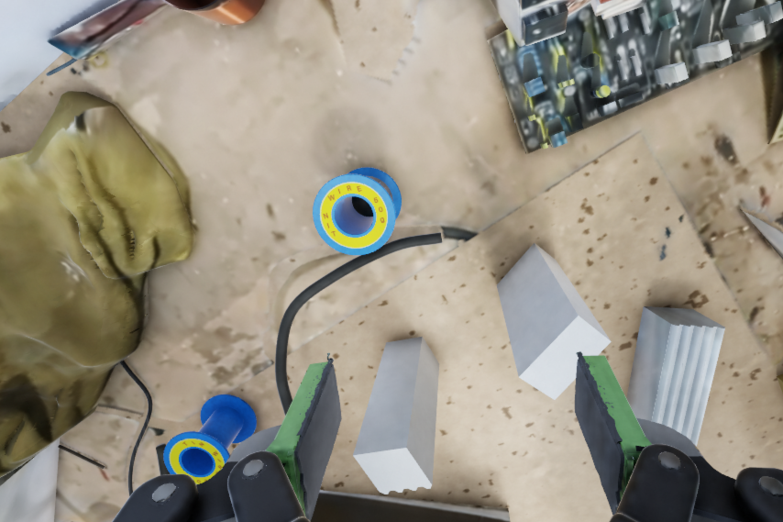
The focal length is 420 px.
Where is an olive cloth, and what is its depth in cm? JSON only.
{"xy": [27, 262], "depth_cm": 27.7}
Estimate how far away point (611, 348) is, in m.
0.32
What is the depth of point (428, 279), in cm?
31.0
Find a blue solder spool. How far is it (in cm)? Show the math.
Position in the image: (329, 217)
Endpoints: (343, 174), (374, 251)
Size in pixels = √((374 − 343)² + (251 − 174)²) = 83 px
Real size ≈ 5.0 cm
Depth = focal length × real size / size in pixels = 420 × 5.0 / 83 = 25.3 cm
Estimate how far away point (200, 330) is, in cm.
33.1
